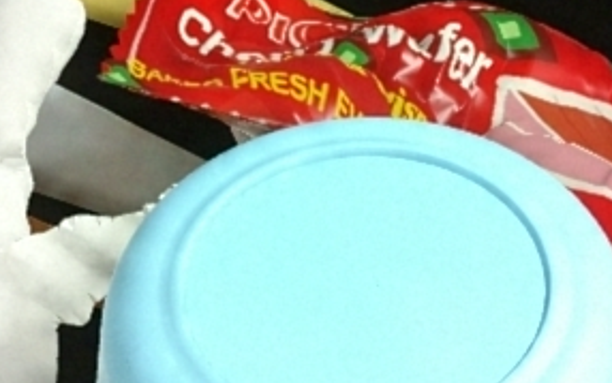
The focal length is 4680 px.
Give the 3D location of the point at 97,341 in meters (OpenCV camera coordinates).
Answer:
(-0.027, 0.020, 0.616)

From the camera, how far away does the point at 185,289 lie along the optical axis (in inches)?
20.05

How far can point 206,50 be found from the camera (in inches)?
23.87

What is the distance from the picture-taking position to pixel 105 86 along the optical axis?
0.646 meters

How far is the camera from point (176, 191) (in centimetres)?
52.1

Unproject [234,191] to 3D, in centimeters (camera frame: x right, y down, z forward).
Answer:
(-0.8, 0.0, 51.8)

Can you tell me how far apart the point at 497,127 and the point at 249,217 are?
0.292ft

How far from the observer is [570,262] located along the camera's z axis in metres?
0.510

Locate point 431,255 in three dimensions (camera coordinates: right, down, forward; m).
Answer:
(0.014, 0.007, 0.511)

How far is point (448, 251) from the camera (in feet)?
1.679

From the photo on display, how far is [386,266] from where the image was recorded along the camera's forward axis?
511mm

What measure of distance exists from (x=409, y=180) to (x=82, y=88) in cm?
13.4

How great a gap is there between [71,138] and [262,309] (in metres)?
0.131

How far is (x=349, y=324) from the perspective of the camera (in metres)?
0.505

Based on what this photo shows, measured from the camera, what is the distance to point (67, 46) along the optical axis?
0.576 meters
